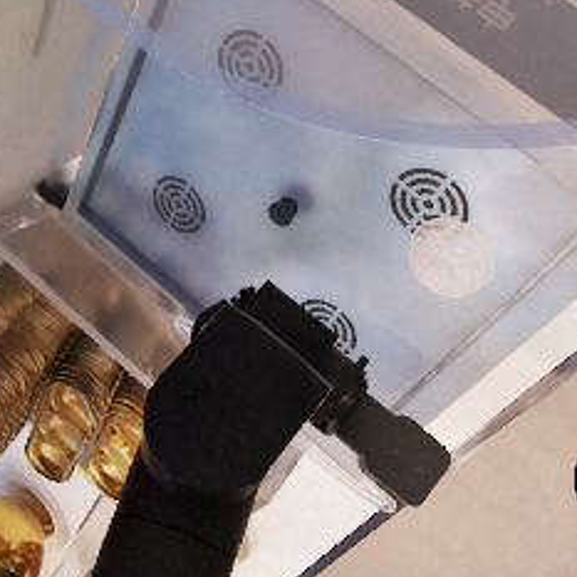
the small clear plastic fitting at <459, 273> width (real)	73 mm
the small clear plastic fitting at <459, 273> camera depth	702 mm
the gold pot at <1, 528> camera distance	1439 mm
